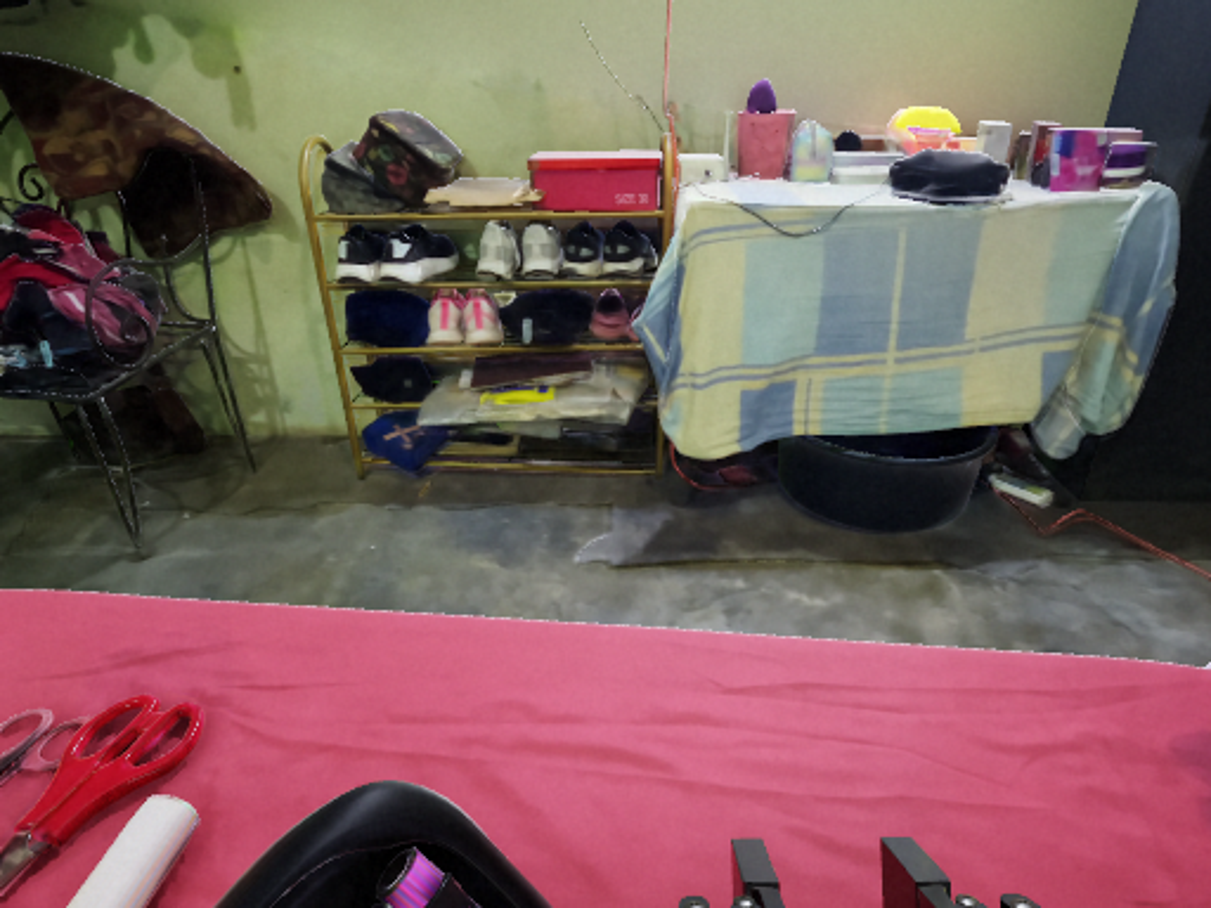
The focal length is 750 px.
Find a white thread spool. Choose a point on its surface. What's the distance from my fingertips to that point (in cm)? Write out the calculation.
Where the fingertips would meet: at (826, 882), depth ≈ 17.2 cm
White thread spool: at (154, 838), depth ≈ 27.2 cm
Forward = object depth − fingertip depth = 27.2 − 17.2 = 10.0 cm
Right of the fingertips ≈ -21.5 cm
Down from the fingertips ≈ 4.1 cm
Total distance = √(forward² + right² + down²) = √(10.0² + (-21.5)² + 4.1²) = 24.1 cm
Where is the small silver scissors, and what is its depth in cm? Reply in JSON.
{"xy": [34, 743], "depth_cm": 34.0}
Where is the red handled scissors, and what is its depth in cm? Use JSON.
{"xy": [88, 786], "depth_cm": 30.9}
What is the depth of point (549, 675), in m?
0.36
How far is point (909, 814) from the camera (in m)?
0.28
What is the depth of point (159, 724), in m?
0.34
